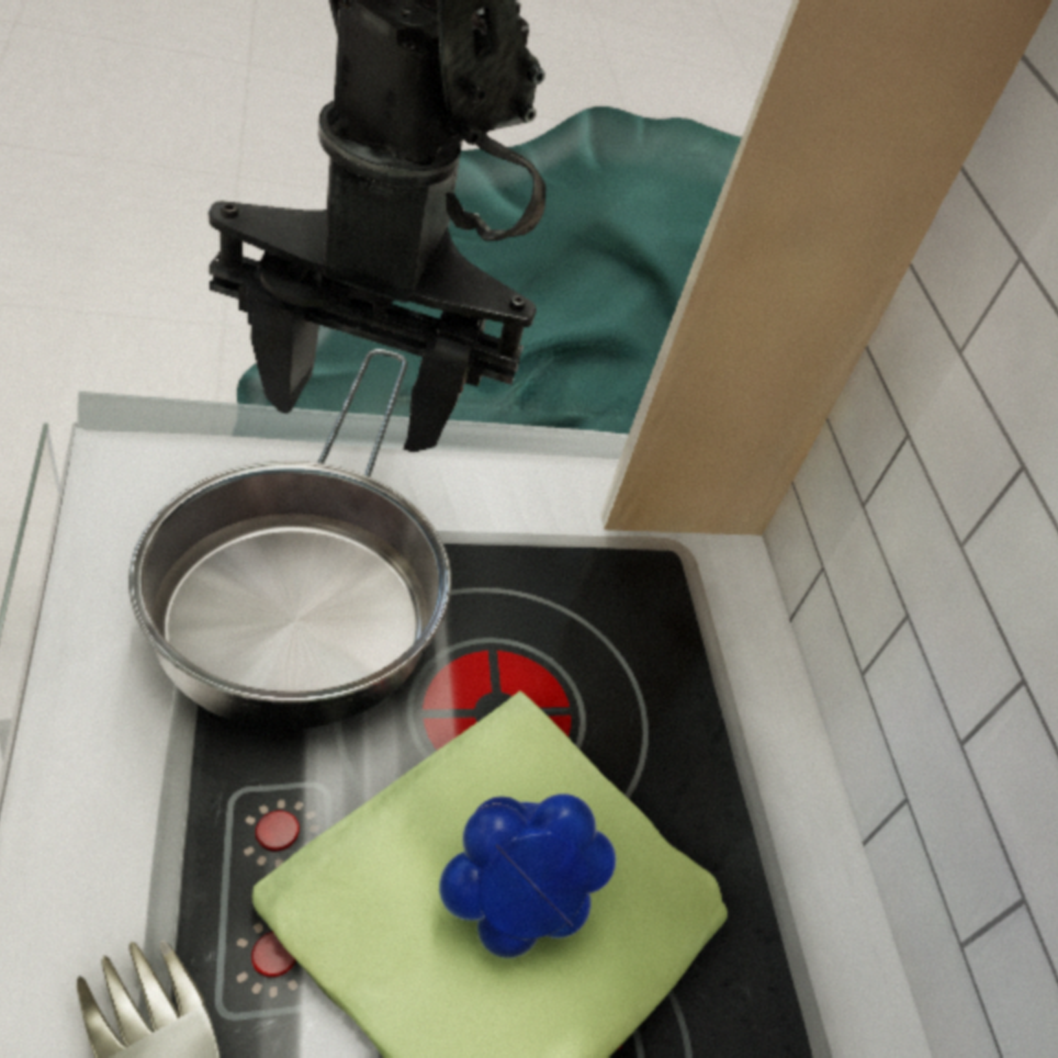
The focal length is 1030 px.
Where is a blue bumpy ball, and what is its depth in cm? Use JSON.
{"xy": [550, 864], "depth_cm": 28.5}
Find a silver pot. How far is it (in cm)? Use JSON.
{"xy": [316, 632], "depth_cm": 35.5}
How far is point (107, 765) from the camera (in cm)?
31.1
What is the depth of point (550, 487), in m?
0.44
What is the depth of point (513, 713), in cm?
34.9
